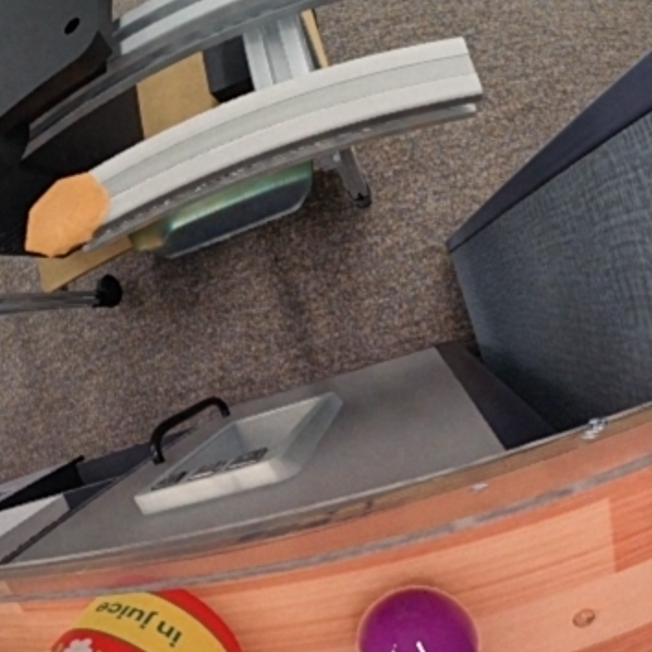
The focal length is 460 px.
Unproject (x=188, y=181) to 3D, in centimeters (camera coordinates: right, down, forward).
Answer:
(-4.0, -4.2, 12.4)

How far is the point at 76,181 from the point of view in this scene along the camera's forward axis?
0.423 ft

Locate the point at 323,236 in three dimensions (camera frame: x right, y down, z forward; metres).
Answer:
(-0.006, -0.128, 0.651)

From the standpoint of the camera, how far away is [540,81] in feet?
1.907

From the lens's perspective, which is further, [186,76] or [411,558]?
[186,76]

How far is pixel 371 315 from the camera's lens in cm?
64.5

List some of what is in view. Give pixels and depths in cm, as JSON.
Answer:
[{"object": "purple toy eggplant", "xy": [437, 632], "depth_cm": 9.1}]

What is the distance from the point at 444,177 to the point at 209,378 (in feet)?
1.502

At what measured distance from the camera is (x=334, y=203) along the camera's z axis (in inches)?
25.43

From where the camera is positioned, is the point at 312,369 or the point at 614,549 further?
the point at 312,369

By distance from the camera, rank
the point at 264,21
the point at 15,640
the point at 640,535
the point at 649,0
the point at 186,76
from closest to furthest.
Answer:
the point at 640,535, the point at 264,21, the point at 15,640, the point at 186,76, the point at 649,0

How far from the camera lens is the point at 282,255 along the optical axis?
2.175 ft

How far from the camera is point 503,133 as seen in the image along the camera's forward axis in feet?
1.960

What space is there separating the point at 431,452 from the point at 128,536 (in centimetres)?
17.2

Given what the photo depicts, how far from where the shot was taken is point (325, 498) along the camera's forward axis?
0.626 ft

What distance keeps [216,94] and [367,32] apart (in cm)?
31.6

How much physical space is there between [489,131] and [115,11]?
0.744 metres

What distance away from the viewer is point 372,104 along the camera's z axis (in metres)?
0.114
